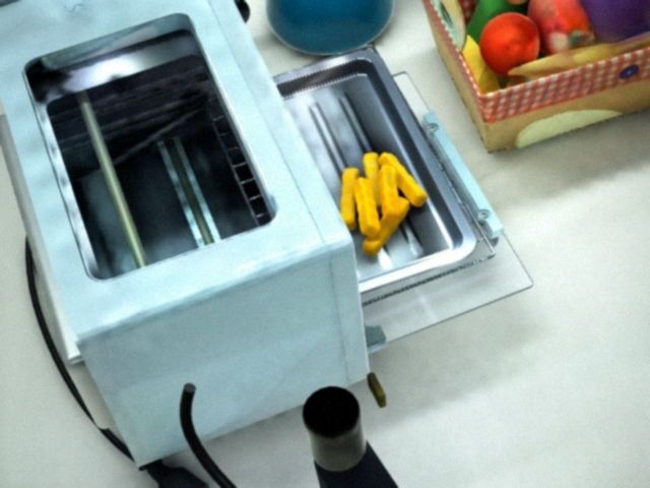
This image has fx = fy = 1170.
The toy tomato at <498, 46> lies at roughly 0.992m from the camera.
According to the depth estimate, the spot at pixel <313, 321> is 0.778m from the camera.
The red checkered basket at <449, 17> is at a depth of 0.961m.
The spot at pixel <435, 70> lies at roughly 1.079m from the camera.
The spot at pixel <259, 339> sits 0.770m from the camera.
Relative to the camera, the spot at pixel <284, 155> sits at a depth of 0.771m.
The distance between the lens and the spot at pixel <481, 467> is 0.849m.
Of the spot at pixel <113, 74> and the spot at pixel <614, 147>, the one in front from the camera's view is the spot at pixel <113, 74>.
